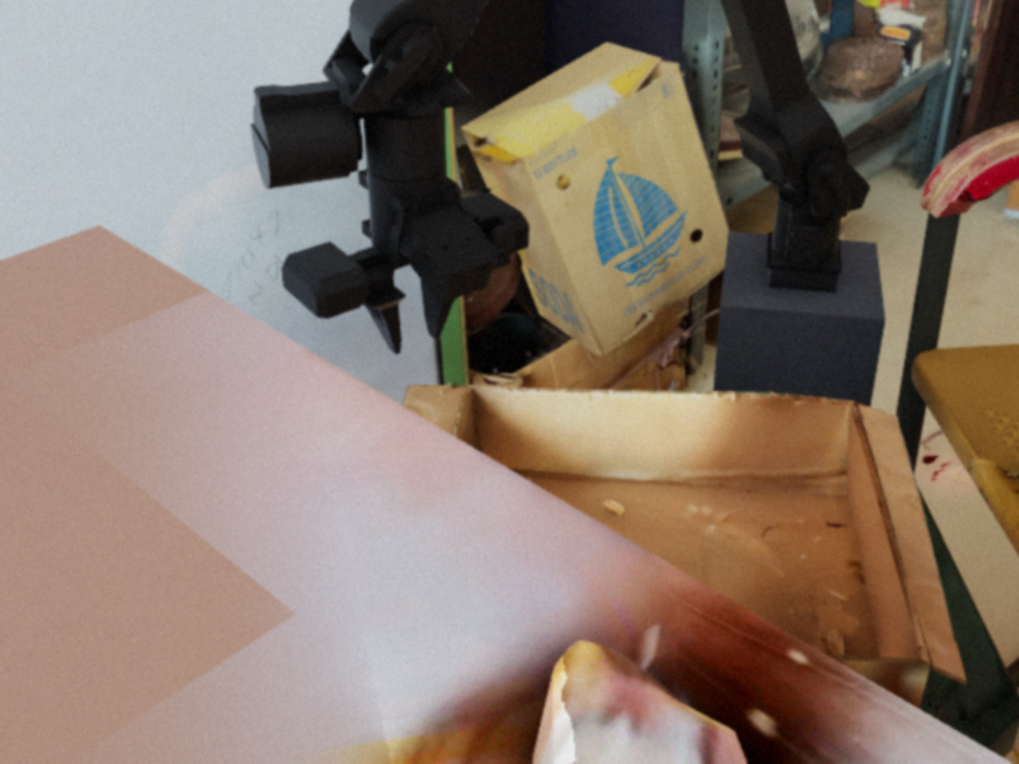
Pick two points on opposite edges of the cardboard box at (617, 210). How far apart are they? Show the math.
Physical span ≈ 31.8 cm
Endpoints: (558, 69), (662, 315)
Span in the image = √((662 - 558)² + (315 - 69)²) = 267 px
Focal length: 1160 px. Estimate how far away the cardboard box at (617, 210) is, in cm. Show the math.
Depth = focal length × physical span / span in the image = 1160 × 31.8 / 267 = 138.2 cm
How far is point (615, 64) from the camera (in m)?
1.353
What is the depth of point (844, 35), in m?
2.029
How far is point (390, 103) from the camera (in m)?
0.766
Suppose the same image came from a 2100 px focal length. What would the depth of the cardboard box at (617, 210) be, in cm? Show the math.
Depth = focal length × physical span / span in the image = 2100 × 31.8 / 267 = 250.1 cm
